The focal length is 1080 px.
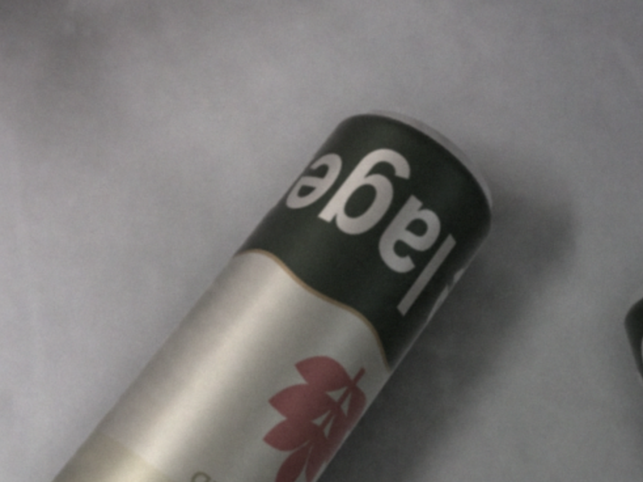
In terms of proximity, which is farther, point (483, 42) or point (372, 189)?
point (483, 42)

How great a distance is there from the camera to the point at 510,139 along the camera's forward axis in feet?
1.206

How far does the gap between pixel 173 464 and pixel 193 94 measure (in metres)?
0.144

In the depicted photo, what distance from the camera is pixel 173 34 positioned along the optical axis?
37.2 cm

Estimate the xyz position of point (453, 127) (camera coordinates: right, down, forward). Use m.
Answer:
(0.045, -0.039, 0.368)

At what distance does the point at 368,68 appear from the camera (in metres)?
0.373

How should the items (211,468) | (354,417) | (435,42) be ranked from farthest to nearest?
(435,42)
(354,417)
(211,468)

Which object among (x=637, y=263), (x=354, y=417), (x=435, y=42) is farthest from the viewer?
(x=435, y=42)

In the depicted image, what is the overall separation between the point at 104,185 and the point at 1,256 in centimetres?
3.9

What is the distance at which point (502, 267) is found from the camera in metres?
0.351

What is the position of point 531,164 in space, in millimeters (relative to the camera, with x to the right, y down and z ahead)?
(71, -26, 365)

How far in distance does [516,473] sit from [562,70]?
0.469ft

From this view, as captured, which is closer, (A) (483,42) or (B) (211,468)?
(B) (211,468)

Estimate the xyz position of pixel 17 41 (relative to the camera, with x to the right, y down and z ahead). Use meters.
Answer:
(-0.102, -0.067, 0.367)

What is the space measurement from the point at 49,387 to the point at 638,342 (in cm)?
17.6

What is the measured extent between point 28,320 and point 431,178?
0.434 feet

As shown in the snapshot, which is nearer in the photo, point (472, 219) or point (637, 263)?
point (472, 219)

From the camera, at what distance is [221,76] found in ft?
1.207

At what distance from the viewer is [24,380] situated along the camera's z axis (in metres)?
0.327

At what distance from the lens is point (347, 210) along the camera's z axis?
293 mm

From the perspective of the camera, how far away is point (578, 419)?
1.099 feet

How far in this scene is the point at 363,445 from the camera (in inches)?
12.90

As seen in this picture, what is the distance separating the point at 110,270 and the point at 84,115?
0.055 metres
